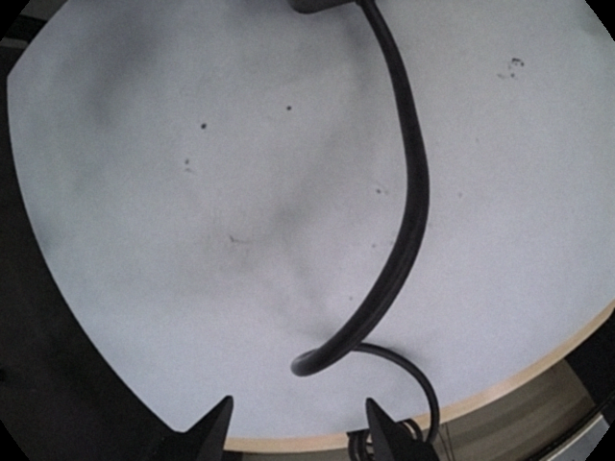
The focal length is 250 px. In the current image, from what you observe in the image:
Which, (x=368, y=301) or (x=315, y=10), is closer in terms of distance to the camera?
(x=368, y=301)

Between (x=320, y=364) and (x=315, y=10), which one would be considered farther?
(x=315, y=10)

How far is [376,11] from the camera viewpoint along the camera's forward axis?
7.5 cm

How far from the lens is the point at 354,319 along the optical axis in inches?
2.53

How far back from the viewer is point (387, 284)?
61mm

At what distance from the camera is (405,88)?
7.7 centimetres

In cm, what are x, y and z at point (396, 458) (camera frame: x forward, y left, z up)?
(4.3, -2.4, -6.0)

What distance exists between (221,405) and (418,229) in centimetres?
8.8

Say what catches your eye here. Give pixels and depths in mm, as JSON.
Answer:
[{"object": "black power cord", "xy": [407, 255], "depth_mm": 61}]

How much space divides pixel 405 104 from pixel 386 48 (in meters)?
0.030

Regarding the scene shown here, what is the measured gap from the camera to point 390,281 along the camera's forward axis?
0.199 feet

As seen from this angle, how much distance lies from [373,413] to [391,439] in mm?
17

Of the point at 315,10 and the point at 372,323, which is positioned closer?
the point at 372,323

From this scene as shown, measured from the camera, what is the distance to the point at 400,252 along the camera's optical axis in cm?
6.2

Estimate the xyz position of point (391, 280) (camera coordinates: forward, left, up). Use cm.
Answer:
(6.1, -2.2, -1.3)

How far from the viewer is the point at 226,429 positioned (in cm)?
6.7

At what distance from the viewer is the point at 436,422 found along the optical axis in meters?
0.129

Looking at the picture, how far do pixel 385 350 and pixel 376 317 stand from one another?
119 millimetres
